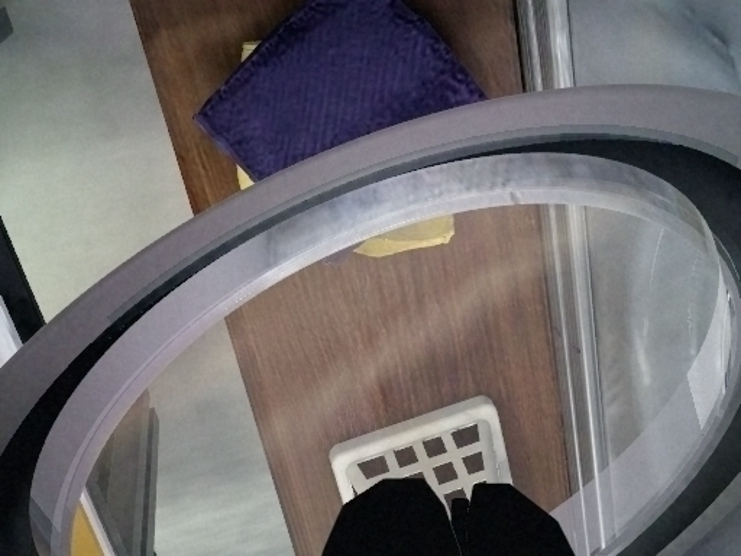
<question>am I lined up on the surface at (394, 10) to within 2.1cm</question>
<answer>No</answer>
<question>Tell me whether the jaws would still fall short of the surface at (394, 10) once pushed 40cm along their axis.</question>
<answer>No</answer>
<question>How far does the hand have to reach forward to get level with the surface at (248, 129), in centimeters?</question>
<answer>27.4cm</answer>
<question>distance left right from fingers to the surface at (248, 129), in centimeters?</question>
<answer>6.3cm to the left</answer>
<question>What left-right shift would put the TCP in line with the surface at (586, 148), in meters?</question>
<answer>0.058m to the right</answer>
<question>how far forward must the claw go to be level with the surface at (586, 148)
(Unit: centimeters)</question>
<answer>16.8cm</answer>
